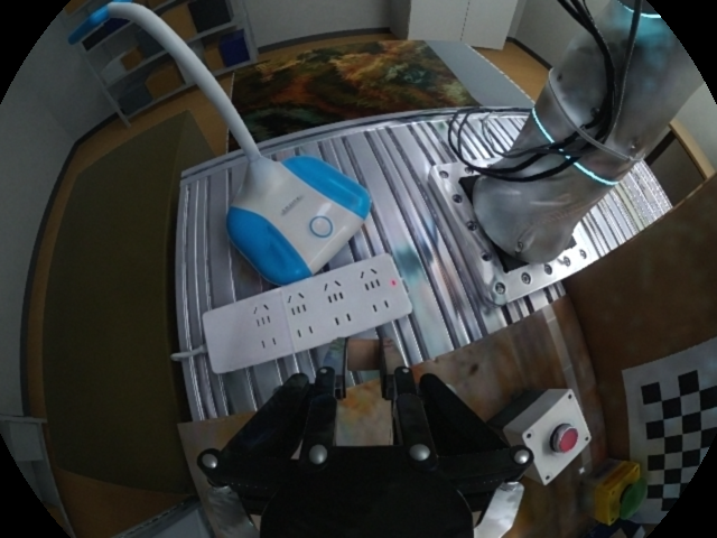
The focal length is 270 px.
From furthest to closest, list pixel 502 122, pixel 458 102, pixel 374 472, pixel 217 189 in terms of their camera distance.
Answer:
pixel 458 102 → pixel 502 122 → pixel 217 189 → pixel 374 472

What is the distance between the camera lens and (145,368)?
1.039 feet

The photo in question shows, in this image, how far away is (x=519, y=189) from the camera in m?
0.256

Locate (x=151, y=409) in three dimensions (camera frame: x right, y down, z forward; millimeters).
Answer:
(-318, 216, 293)

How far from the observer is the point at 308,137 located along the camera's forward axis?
0.435 meters

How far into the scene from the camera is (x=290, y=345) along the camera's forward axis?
268mm

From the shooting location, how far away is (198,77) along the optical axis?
17.6cm

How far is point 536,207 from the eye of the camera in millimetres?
248

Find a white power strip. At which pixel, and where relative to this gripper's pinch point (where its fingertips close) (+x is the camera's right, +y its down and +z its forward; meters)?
(326, 296), offset (-0.037, -0.021, 0.118)

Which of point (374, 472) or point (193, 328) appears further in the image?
point (193, 328)

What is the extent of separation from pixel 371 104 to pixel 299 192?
2.006 ft

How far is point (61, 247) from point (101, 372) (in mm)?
426

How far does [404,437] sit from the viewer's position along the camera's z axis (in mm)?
77

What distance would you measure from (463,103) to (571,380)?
0.874 meters

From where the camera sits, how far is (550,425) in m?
0.180

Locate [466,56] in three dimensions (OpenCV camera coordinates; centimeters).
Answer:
(50.9, -100.0, 93.3)

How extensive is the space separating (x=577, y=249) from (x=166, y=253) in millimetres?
677

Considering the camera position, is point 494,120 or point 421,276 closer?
point 421,276
